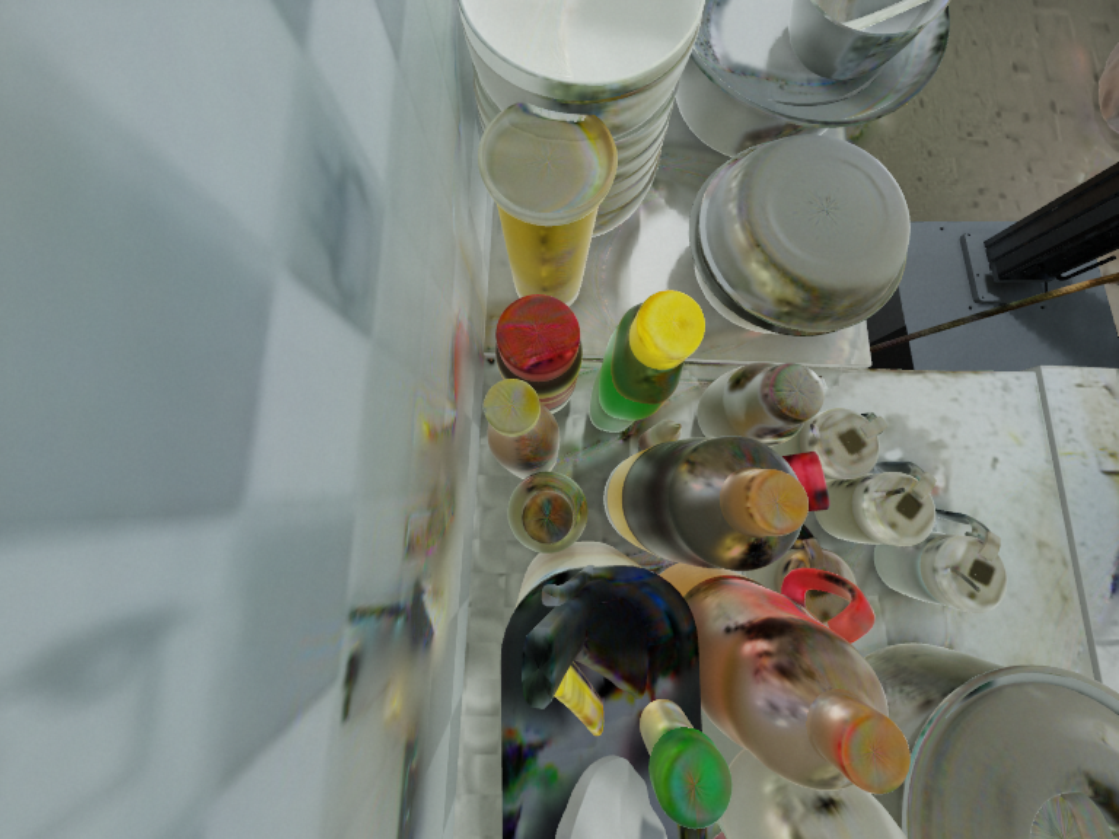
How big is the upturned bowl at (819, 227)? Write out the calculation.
Physical size ≈ 21.2 cm
Opposite edges: (805, 134), (805, 331)
Apparent size = 331 - 134 = 197 px
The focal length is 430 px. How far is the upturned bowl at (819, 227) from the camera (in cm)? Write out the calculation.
Depth = focal length · physical size / apparent size = 430 · 21.2 / 197 = 46.3 cm
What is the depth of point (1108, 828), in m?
0.34
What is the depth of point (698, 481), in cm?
27.0
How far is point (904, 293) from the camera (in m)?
1.08
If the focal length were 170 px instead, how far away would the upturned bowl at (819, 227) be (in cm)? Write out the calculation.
Depth = focal length · physical size / apparent size = 170 · 21.2 / 197 = 18.3 cm
